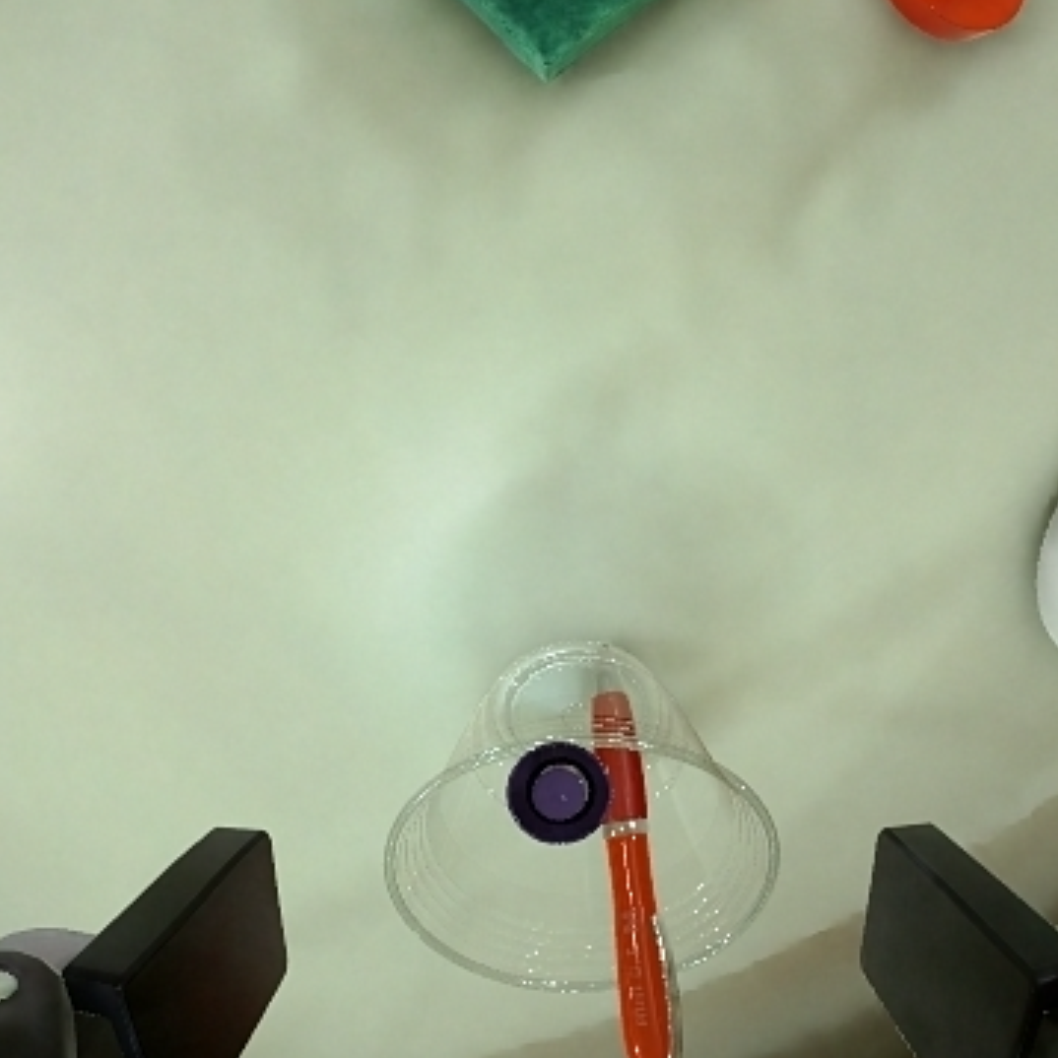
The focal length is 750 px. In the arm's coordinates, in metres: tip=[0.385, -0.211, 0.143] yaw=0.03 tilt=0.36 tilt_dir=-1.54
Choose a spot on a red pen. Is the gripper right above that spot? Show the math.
Red pen: pixel (648, 982)
Going straight down, the gripper lands at: (565, 519)
Error right in the picture ≈ 0.021 m
Error up in the picture ≈ -0.097 m
Picture right, in the arm's axes = (cos(yaw), sin(yaw)) = (cos(0.03), sin(0.03)) = (1.000, 0.030)
Picture up, in the arm's axes = (-sin(yaw), cos(yaw)) = (-0.030, 1.000)
Move = error right × picture right + error up × picture up = 0.021 × (1.000, 0.030) + (-0.097) × (-0.030, 1.000) = (0.024, -0.096) m
Target = tip + move = (0.385, -0.211) + (0.024, -0.096) = (0.409, -0.307) m
Distance to move = √(0.024² + (-0.096)²) = 0.099 m
Lined up (within 0.02 m)? 0.099 ≥ 0.02, so no
